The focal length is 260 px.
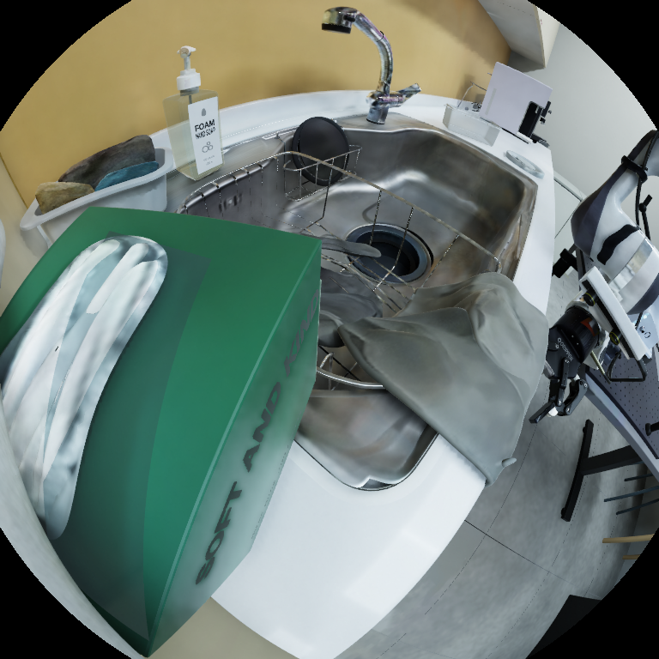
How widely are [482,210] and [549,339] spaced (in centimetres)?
55.1

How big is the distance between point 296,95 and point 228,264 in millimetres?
634

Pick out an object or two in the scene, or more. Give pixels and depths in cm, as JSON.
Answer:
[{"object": "silver wire sink rack", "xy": [323, 162], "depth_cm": 36.4}, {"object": "silver faucet", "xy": [375, 99], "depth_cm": 45.9}, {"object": "clear container", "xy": [476, 126], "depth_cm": 55.1}, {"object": "clear soap dispenser bottle", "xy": [191, 132], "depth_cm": 24.8}]

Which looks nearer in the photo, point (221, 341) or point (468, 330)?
point (221, 341)

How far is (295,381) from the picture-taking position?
3.95 inches

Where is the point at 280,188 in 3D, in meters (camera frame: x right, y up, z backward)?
(-0.103, 0.294, -0.491)

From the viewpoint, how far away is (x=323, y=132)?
0.455 meters

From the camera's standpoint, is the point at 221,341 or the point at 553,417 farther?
the point at 553,417

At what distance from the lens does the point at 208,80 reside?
286 mm

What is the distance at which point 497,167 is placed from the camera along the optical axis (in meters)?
0.533

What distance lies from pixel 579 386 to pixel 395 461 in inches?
12.30

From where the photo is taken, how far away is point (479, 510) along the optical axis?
807 mm

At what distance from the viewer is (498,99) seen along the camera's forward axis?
82.2cm

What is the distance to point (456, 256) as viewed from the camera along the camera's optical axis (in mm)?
538

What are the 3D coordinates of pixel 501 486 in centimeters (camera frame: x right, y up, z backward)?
(76.5, -69.6, -85.8)

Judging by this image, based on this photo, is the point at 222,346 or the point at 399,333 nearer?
the point at 222,346

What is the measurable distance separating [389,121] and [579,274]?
29.06 inches

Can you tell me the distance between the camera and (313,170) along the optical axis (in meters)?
0.488
